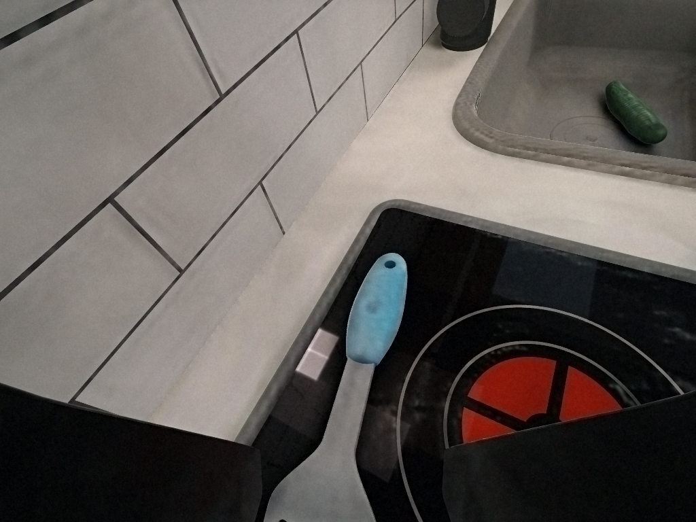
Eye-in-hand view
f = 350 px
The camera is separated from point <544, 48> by 335 mm.
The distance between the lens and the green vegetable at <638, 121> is 261 mm.
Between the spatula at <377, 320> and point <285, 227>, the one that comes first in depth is the spatula at <377, 320>.
